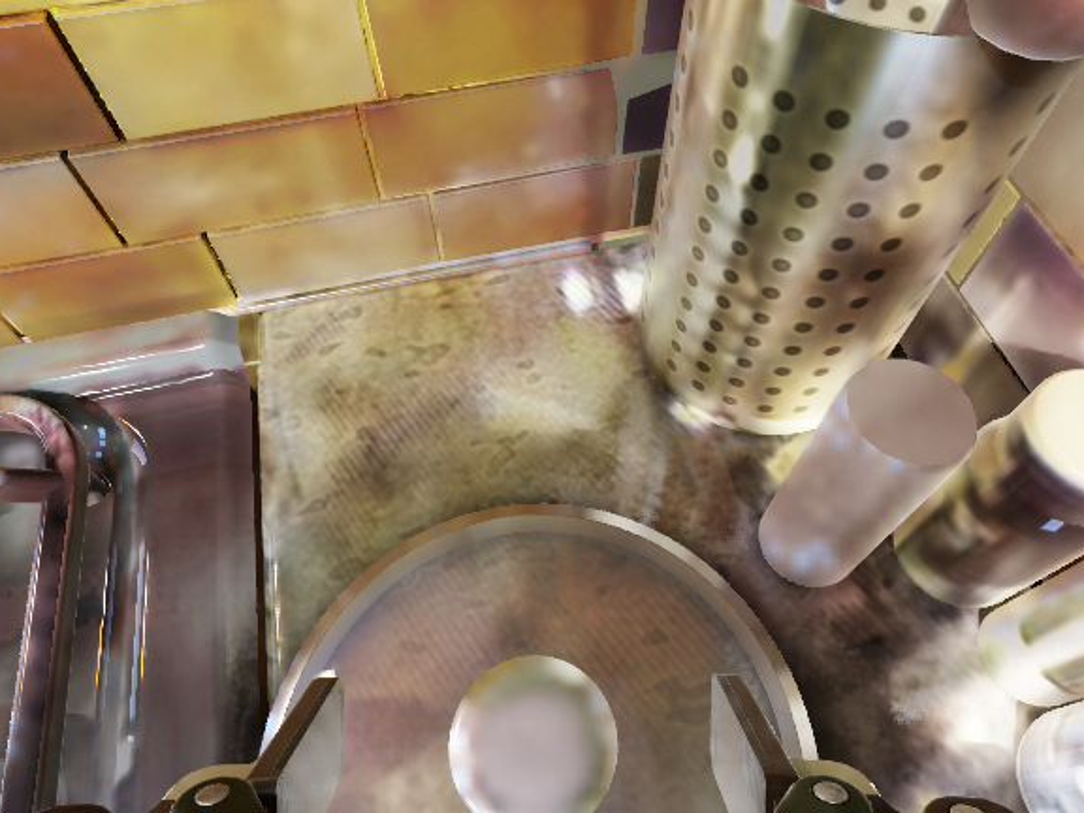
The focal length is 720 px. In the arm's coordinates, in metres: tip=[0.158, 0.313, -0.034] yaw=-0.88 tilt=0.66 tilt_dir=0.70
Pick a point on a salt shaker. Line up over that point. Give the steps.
Salt shaker: pixel (810, 527)
Where the gripper would land: (534, 721)
Gap right in the image ≈ 0.091 m
Gap up in the image ≈ 0.063 m
Image right, in the arm's axes = (cos(yaw), sin(yaw)) = (cos(-0.88), sin(-0.88)) = (0.637, -0.771)
Image up, in the arm's axes = (-sin(yaw), cos(yaw)) = (0.771, 0.637)
Move = gap right * image right + gap up * image up = 0.091 * (0.637, -0.771) + 0.063 * (0.771, 0.637) = (0.107, -0.030) m
Goal = tip + move = (0.158, 0.313) + (0.107, -0.030) = (0.265, 0.283) m
Distance to move = sqrt(0.107^2 + (-0.030)^2) = 0.111 m
Already lined up (within 0.02 m)? 0.111 >= 0.02, so no
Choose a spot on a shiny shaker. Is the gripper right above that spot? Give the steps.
Shiny shaker: pixel (1036, 653)
Where the gripper would land: (534, 721)
Gap right in the image ≈ 0.161 m
Gap up in the image ≈ 0.025 m
Image right, in the arm's axes = (cos(yaw), sin(yaw)) = (cos(-0.88), sin(-0.88)) = (0.637, -0.771)
Image up, in the arm's axes = (-sin(yaw), cos(yaw)) = (0.771, 0.637)
Move = gap right * image right + gap up * image up = 0.161 * (0.637, -0.771) + 0.025 * (0.771, 0.637) = (0.122, -0.108) m
Goal = tip + move = (0.158, 0.313) + (0.122, -0.108) = (0.280, 0.205) m
Distance to move = sqrt(0.122^2 + (-0.108)^2) = 0.163 m
Lined up (within 0.02 m)? 0.163 >= 0.02, so no
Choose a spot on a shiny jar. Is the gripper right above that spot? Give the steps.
Shiny jar: pixel (960, 554)
Where the gripper would land: (534, 721)
Gap right in the image ≈ 0.144 m
Gap up in the image ≈ 0.057 m
Image right, in the arm's axes = (cos(yaw), sin(yaw)) = (cos(-0.88), sin(-0.88)) = (0.637, -0.771)
Image up, in the arm's axes = (-sin(yaw), cos(yaw)) = (0.771, 0.637)
Move = gap right * image right + gap up * image up = 0.144 * (0.637, -0.771) + 0.057 * (0.771, 0.637) = (0.136, -0.075) m
Goal = tip + move = (0.158, 0.313) + (0.136, -0.075) = (0.294, 0.238) m
Distance to move = sqrt(0.136^2 + (-0.075)^2) = 0.155 m
Lined up (within 0.02 m)? 0.155 >= 0.02, so no
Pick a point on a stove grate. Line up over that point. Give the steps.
Stove grate: pixel (72, 482)
Where the gripper would land: (534, 721)
Gap right in the image ≈ -0.179 m
Gap up in the image ≈ 0.090 m
Image right, in the arm's axes = (cos(yaw), sin(yaw)) = (cos(-0.88), sin(-0.88)) = (0.637, -0.771)
Image up, in the arm's axes = (-sin(yaw), cos(yaw)) = (0.771, 0.637)
Move = gap right * image right + gap up * image up = -0.179 * (0.637, -0.771) + 0.090 * (0.771, 0.637) = (-0.045, 0.195) m
Goal = tip + move = (0.158, 0.313) + (-0.045, 0.195) = (0.113, 0.508) m
Distance to move = sqrt((-0.045)^2 + 0.195^2) = 0.200 m
Already lined up (within 0.02 m)? 0.200 >= 0.02, so no
